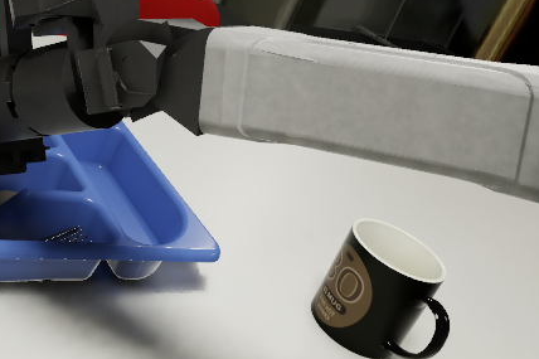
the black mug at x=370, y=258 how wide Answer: ~114 millimetres
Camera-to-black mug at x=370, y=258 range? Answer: ~652 millimetres
